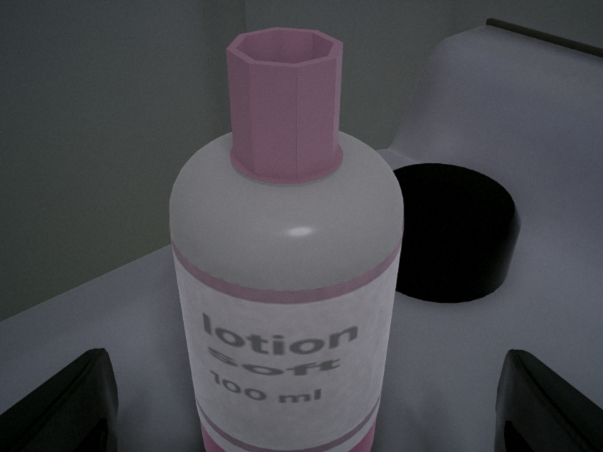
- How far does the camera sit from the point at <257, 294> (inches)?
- Roughly 3.8 inches.
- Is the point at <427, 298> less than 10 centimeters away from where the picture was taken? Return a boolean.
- False
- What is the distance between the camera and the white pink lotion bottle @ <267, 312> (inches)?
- Roughly 3.8 inches.
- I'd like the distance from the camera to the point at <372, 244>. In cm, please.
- Roughly 9.7 centimeters.
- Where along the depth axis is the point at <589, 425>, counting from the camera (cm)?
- Roughly 8.1 centimeters.
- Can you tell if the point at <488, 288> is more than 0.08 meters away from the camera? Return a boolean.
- True
